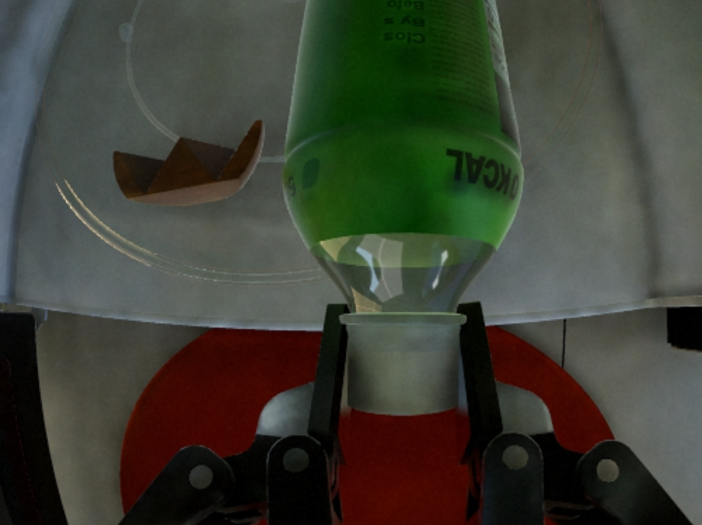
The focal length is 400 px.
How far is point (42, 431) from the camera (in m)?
0.181
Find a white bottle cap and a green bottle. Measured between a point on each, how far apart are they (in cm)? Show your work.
White bottle cap: pixel (377, 392), depth ≈ 8.3 cm
Green bottle: pixel (376, 94), depth ≈ 8.2 cm
Difference in the image plane ≈ 6.5 cm
Depth difference = 8.3 - 8.2 = 0.1 cm
Total distance = √(difference in the image plane² + depth difference²) = √(6.5² + 0.1²) = 6.5 cm
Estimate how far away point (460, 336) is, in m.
0.092
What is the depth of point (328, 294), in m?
0.184
